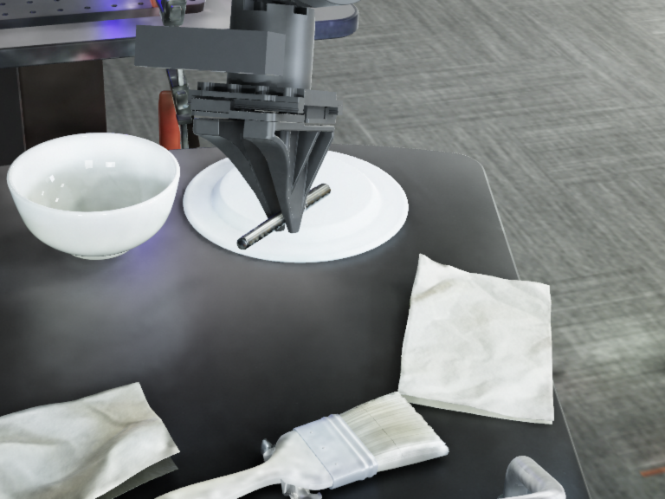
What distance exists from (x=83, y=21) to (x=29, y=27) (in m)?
0.051

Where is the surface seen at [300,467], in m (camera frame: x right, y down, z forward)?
(-0.020, 0.136, 0.791)

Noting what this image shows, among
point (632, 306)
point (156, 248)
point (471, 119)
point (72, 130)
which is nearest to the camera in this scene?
point (156, 248)

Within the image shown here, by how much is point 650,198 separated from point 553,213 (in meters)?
0.220

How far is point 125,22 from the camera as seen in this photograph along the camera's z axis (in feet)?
3.952

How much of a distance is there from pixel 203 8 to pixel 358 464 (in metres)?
0.597

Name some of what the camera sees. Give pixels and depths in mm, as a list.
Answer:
- wrinkled paper [465,337]: 925 mm
- dark rod [275,220]: 884 mm
- paint brush [299,450]: 804 mm
- white bowl [80,214]: 937 mm

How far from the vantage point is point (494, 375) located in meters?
0.888

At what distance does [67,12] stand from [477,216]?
1.428 feet

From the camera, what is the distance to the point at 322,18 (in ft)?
4.051

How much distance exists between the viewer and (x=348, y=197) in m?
1.076

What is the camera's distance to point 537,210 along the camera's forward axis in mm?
2492

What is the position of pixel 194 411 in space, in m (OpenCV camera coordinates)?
(-0.092, 0.109, 0.851)

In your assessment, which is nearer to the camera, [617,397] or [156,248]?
[156,248]

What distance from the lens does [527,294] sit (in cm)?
97.7

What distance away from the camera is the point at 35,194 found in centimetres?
102.0

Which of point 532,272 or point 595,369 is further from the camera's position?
point 532,272

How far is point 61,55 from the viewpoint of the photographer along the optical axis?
45.69 inches
